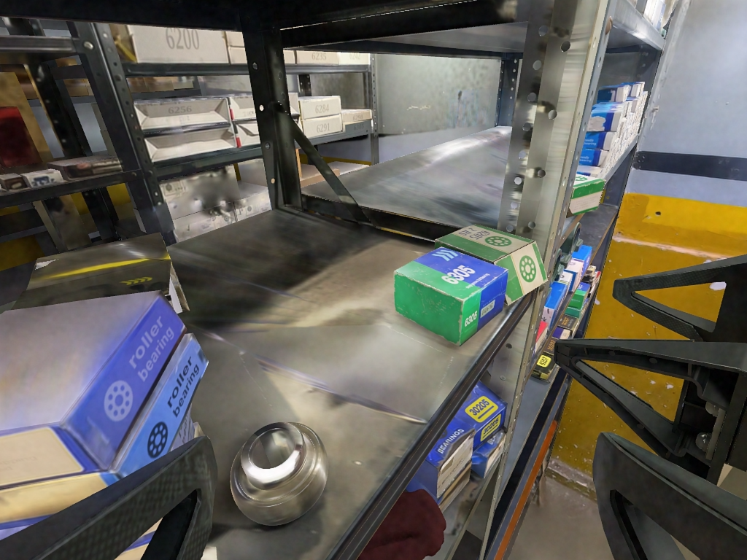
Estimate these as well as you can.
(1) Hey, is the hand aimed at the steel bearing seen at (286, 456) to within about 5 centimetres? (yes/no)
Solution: No
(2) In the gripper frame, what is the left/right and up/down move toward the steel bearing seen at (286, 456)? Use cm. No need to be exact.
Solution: You'd move 6 centimetres left and 8 centimetres down.
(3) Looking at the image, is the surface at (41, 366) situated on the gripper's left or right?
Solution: Easy: left.
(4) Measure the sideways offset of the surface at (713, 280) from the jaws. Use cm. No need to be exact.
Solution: It's 19 centimetres right.
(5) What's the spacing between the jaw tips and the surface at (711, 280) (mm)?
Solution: approx 240 millimetres
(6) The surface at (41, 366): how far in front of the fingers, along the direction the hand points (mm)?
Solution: Around 29 millimetres to go.
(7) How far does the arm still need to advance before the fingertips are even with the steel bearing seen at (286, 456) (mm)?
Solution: About 81 millimetres.
